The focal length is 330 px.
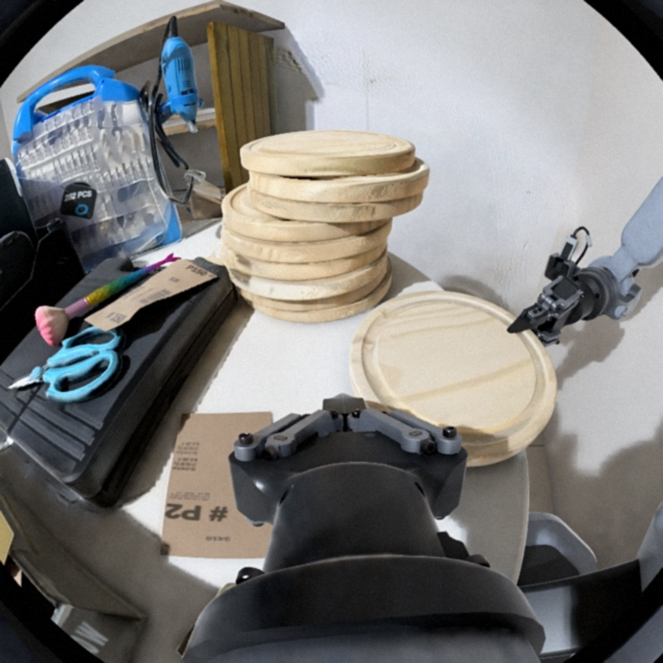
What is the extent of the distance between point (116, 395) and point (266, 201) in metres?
0.222

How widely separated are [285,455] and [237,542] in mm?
136

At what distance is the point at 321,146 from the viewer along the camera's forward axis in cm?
30.7

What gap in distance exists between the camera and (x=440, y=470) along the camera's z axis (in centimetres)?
10.3

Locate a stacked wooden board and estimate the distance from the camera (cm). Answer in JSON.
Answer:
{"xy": [368, 238], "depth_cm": 31.4}

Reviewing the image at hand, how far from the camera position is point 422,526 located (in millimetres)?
64

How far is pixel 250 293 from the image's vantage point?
1.150 feet

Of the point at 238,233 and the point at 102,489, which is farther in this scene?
the point at 238,233

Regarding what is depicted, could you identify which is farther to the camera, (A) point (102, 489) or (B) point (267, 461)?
(A) point (102, 489)

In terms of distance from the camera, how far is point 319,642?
2.8 centimetres

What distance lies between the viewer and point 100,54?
0.466 m

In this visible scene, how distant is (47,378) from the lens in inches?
8.41

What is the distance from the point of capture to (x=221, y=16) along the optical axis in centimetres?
46.1

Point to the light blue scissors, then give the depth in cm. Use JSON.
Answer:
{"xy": [99, 355], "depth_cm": 23.3}

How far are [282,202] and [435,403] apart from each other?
22.2cm

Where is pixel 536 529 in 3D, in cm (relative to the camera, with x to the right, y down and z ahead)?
(42.3, 40.9, 49.0)

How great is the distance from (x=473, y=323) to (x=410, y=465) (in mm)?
246

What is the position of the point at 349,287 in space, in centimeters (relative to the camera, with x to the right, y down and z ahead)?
(1.8, -4.6, 33.2)
